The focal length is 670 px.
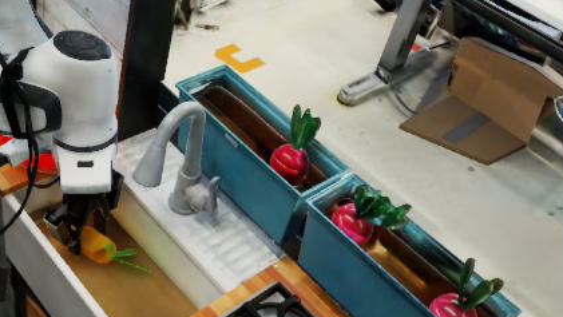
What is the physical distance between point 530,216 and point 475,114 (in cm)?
44.8

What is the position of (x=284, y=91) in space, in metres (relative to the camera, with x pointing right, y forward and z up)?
(0.007, 2.262, 0.225)

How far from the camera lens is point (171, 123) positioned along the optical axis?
83.1cm

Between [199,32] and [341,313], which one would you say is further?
[199,32]

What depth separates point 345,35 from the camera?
2.62 m

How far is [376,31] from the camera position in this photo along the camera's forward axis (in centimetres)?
269.7

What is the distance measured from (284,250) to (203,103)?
0.25 meters

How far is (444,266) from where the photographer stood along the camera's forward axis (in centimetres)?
84.2

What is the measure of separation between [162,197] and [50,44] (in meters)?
0.32

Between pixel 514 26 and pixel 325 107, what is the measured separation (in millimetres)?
1672

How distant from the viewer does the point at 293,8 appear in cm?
269.3

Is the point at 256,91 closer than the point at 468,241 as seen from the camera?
Yes

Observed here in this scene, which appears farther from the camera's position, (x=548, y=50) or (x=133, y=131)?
(x=133, y=131)

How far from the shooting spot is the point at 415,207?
1978mm

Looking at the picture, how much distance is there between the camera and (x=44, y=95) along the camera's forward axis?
0.79m

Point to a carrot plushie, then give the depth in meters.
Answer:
(106,248), 0.998 meters

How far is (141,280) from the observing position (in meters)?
1.01

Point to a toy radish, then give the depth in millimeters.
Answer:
(462, 316), 769 millimeters

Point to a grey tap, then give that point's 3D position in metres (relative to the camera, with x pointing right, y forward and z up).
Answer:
[153, 154], at (-0.162, 0.838, 0.005)

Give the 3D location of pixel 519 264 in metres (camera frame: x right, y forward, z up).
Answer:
(0.649, 1.903, -0.289)
